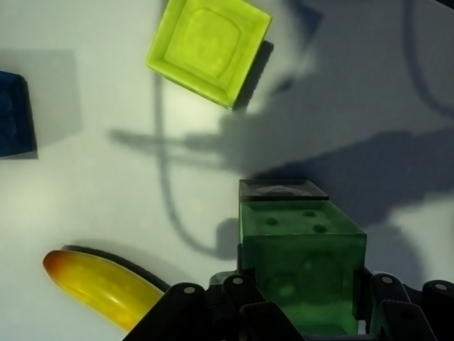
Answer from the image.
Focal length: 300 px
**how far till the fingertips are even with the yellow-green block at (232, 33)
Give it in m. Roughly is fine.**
about 0.03 meters

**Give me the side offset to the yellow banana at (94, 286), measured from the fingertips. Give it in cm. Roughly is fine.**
left 13 centimeters

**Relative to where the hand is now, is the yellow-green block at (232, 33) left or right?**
left

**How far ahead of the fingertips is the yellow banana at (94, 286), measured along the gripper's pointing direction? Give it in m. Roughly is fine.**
about 0.05 meters

